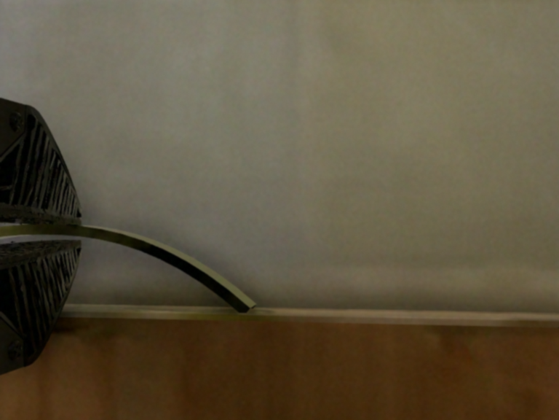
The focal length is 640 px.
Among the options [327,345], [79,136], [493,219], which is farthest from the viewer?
[79,136]

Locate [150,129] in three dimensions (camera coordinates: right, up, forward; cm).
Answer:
(-4.3, 2.7, 21.1)

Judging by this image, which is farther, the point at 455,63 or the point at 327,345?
the point at 455,63

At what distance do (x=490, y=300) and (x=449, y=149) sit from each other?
0.155ft

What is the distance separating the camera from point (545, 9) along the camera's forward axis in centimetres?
19.2

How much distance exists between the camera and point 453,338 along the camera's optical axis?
0.529ft

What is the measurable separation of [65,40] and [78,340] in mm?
103

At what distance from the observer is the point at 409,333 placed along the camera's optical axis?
6.42 inches

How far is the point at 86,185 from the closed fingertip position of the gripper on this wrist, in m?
0.02

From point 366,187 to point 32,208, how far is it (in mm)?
98

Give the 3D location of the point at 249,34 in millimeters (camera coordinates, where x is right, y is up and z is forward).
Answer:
(-10, 57, 206)

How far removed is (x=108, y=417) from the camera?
0.17 m

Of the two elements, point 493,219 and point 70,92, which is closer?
point 493,219

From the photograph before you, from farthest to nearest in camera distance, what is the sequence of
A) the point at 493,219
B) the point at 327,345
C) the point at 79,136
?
the point at 79,136 > the point at 493,219 > the point at 327,345

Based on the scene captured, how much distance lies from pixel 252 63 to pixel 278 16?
0.02 metres

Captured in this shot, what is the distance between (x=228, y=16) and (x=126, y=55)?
3.7 cm

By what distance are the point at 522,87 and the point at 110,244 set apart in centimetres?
14.0

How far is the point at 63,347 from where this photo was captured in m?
0.18

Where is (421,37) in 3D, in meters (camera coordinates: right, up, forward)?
(0.044, 0.053, 0.198)

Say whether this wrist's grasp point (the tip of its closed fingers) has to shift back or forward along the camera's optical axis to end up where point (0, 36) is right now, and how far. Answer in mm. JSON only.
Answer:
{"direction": "forward", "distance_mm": 21}

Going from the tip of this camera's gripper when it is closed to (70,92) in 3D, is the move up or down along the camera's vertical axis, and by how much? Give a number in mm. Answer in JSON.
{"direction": "up", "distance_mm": 47}

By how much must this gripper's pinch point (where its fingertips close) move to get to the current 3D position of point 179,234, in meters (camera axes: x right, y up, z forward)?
(0.034, -0.001, 0.009)

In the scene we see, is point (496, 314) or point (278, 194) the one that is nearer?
point (496, 314)

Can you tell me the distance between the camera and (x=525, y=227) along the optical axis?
191 mm

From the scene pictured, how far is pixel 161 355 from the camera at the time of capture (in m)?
0.17

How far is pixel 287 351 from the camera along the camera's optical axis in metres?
0.17

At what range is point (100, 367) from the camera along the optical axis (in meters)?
0.18
